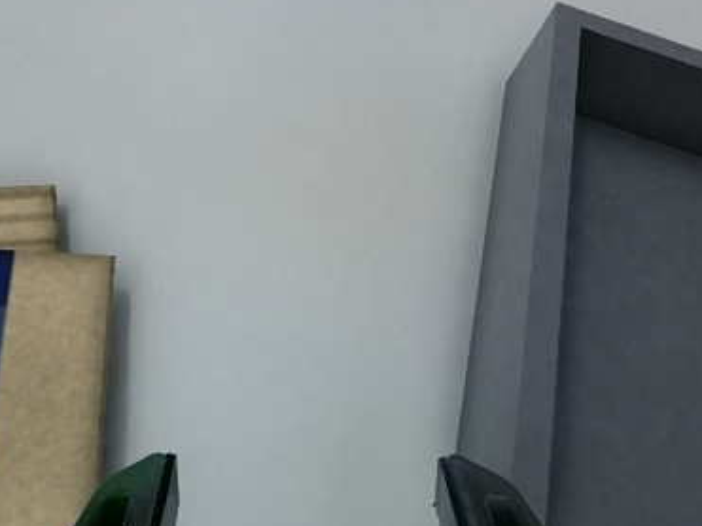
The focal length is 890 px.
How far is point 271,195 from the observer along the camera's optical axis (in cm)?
25.6

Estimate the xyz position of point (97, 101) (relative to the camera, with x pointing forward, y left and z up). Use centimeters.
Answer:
(25.6, 7.5, 4.8)

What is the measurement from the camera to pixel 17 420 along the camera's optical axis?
19.4 centimetres

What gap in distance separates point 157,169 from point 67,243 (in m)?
0.035

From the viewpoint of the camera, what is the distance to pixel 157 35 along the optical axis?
0.274 meters

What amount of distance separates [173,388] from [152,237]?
43 millimetres

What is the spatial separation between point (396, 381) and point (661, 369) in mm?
76

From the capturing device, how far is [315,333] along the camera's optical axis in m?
0.239

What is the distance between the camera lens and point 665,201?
28.9cm

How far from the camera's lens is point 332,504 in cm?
21.9

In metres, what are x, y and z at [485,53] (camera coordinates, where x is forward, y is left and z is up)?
(0.308, -0.046, 0.073)

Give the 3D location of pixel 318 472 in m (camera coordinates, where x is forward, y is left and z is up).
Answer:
(0.222, 0.008, -0.050)

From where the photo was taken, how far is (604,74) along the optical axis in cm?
28.1

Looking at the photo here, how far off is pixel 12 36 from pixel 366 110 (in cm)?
11.1

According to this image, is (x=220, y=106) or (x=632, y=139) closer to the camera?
(x=220, y=106)

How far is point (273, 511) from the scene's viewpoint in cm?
21.5

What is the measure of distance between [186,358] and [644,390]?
0.407 feet

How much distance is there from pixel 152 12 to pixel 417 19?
0.092 meters

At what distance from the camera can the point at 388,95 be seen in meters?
0.287
